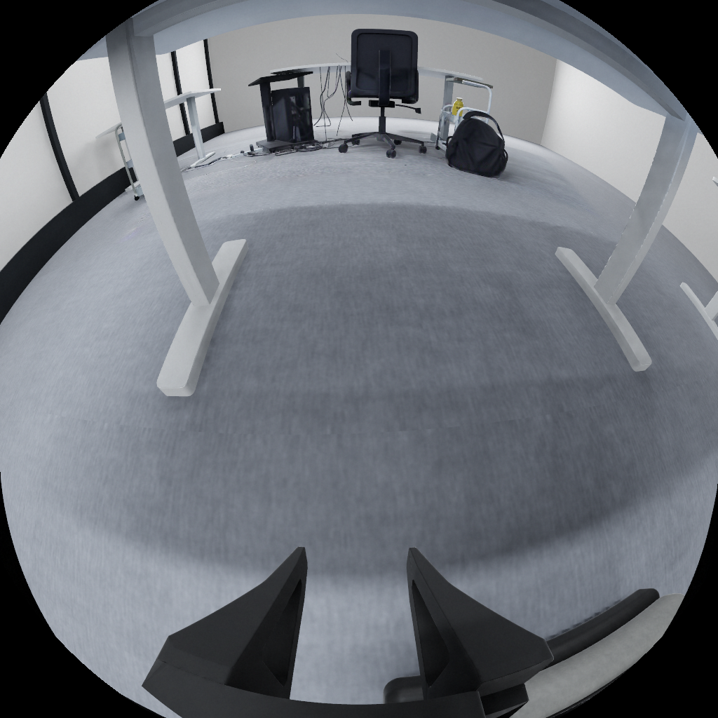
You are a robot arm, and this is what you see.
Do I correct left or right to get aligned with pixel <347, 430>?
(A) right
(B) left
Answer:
B
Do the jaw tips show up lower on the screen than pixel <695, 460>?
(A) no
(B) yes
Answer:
B
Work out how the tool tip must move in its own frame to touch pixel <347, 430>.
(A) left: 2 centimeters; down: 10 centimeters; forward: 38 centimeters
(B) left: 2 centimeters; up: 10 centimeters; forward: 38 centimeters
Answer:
A
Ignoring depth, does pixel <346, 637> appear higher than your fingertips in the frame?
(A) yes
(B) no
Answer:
B
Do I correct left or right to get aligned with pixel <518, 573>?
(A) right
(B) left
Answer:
A
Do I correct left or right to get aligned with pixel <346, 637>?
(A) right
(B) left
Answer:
B
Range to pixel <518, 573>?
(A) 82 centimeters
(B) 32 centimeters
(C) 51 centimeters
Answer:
B
